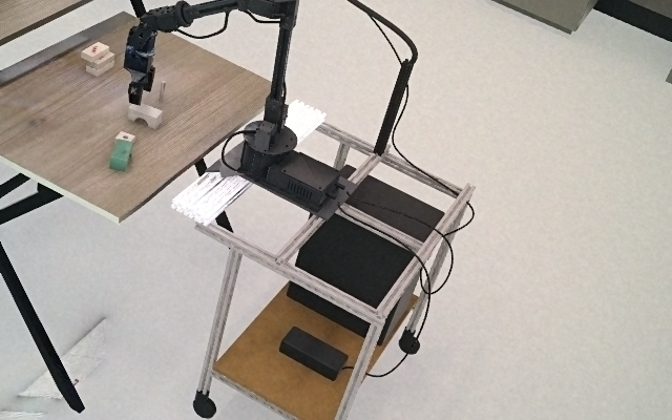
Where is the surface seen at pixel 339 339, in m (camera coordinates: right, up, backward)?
(0.008, -0.289, -2.058)

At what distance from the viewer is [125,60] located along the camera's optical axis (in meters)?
1.791

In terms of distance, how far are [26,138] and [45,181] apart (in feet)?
0.426

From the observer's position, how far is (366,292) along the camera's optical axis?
200.6 centimetres

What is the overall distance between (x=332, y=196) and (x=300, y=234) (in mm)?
102

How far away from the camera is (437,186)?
6.704 feet

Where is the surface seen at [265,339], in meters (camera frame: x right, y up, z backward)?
(-0.154, -0.281, -2.003)

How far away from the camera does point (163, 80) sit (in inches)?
79.55

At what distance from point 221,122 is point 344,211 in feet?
1.083

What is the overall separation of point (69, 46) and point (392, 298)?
36.92 inches

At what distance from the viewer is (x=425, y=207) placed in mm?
2006

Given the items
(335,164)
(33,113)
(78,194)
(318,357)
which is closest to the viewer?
(78,194)

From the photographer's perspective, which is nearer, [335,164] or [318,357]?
[318,357]

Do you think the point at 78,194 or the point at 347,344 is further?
the point at 347,344

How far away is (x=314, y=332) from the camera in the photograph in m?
2.057

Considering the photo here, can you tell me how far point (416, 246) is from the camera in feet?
6.028

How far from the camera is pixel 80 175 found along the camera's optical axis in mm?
1702
